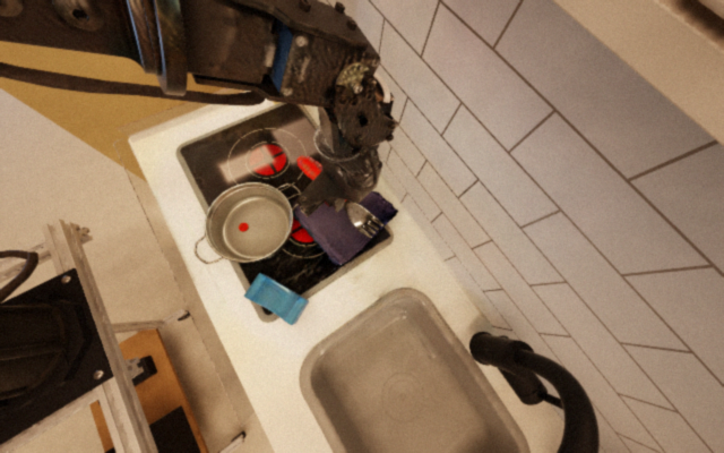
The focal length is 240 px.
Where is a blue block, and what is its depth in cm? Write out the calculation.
Pixel: (277, 302)
Edge pixels: (252, 283), (302, 314)
Span in pixels = sqrt((302 - 252)^2 + (314 - 283)^2) = 59 px
True span ≈ 6.4 cm
Depth = focal length * true span / span in pixels = 240 * 6.4 / 59 = 26.0 cm
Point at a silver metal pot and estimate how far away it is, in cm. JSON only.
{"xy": [247, 247], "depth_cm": 30.7}
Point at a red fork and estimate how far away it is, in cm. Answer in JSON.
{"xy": [353, 208], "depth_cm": 28.4}
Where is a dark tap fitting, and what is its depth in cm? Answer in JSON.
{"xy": [541, 395], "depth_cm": 23.7}
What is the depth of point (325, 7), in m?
0.106
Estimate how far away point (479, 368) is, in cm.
28.7
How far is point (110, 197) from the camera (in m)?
0.998
